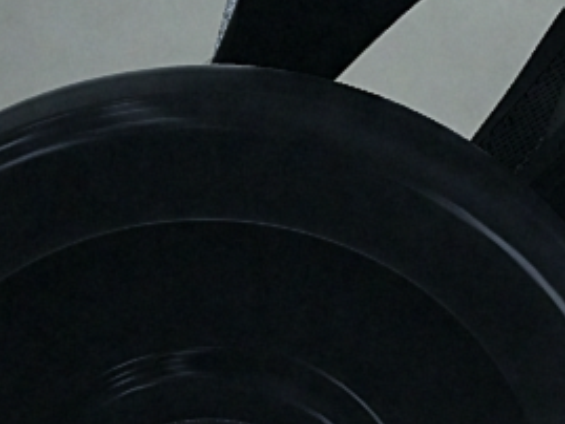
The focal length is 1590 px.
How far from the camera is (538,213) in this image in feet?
0.50

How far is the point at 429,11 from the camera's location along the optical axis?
69.3 cm

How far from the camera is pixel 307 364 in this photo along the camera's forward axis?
15.5cm

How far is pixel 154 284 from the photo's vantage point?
153 millimetres

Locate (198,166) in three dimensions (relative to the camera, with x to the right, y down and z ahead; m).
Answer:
(-0.008, -0.004, 0.146)

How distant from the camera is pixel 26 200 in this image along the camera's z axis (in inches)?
5.79

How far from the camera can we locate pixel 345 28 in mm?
183

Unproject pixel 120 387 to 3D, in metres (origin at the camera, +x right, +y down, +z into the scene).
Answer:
(-0.015, 0.017, 0.154)

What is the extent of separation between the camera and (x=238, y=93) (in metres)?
0.15

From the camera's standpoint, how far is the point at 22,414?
0.516 ft

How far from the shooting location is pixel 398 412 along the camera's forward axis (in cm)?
15.7
